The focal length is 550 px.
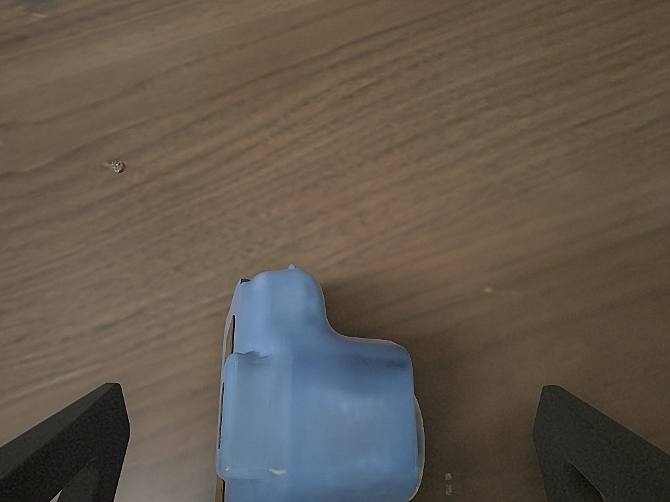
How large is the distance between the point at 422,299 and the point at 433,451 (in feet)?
0.147

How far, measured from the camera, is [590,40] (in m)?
0.209

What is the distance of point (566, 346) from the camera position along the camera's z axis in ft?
0.552

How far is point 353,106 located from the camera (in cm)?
19.7

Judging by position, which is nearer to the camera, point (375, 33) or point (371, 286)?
point (371, 286)

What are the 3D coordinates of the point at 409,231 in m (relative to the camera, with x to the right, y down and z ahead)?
(0.024, -0.007, 0.181)

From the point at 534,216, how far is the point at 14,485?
16.0 cm

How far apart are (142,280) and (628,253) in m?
0.156

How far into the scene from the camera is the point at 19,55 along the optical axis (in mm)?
202

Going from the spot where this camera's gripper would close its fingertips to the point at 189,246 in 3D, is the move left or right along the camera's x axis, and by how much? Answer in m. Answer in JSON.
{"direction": "left", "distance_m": 0.046}

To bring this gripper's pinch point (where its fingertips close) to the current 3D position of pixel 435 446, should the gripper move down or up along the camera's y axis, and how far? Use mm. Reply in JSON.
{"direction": "down", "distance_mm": 23}

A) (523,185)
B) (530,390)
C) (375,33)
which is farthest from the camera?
(375,33)

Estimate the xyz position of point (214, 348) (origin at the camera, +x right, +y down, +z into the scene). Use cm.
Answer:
(-3.6, 2.9, 16.6)

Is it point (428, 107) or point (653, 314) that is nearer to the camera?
point (653, 314)

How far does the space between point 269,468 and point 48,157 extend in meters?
0.143

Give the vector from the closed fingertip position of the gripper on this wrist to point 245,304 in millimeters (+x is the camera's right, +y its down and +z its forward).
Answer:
(-18, -21, 1)

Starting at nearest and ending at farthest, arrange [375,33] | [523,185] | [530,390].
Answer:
1. [530,390]
2. [523,185]
3. [375,33]

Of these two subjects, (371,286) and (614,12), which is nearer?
(371,286)

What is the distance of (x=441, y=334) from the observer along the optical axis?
0.169 metres

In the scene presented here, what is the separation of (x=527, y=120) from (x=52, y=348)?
173 mm

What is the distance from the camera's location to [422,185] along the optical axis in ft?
0.612

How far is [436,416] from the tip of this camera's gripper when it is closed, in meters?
0.057

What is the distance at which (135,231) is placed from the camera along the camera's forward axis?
0.587ft

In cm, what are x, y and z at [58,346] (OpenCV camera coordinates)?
(-8.3, 2.9, 16.6)

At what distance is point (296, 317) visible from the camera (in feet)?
0.374

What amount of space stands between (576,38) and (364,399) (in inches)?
6.80

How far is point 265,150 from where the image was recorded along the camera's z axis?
0.624ft
